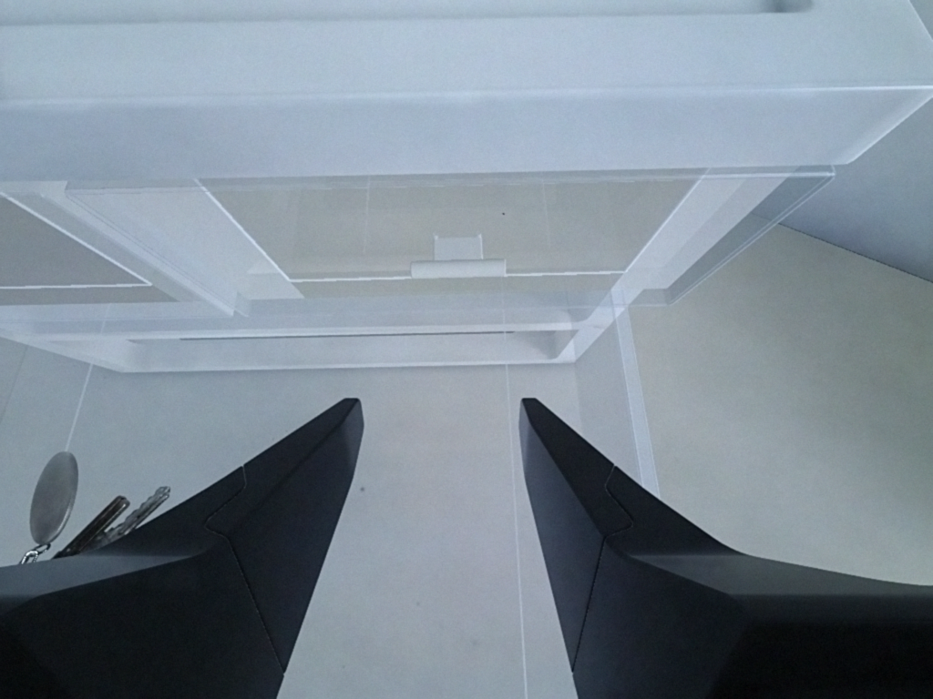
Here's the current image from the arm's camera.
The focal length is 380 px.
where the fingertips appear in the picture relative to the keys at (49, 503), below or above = above
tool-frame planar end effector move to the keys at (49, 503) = left by 19 cm and down by 8 cm
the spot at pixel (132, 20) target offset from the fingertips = left by 6 cm, up by 9 cm and forward by 1 cm
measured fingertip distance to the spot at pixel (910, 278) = 44 cm
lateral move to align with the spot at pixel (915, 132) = right by 29 cm
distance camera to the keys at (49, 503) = 18 cm
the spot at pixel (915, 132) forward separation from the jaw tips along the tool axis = 19 cm
